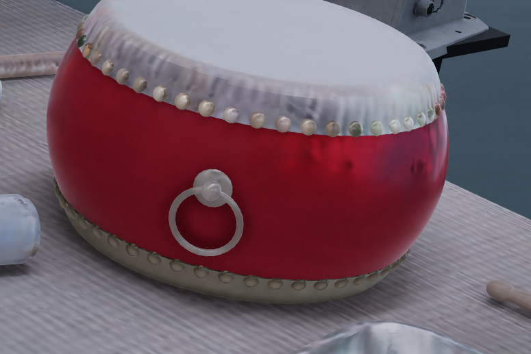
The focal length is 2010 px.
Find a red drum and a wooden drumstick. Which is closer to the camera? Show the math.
Red drum: pixel (211, 189), depth: about 108.1 cm
Wooden drumstick: pixel (503, 289), depth: about 119.7 cm
Depths: 108.1 < 119.7
Answer: red drum
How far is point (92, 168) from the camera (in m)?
1.125
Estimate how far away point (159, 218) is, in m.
1.108
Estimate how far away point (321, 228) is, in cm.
110.4
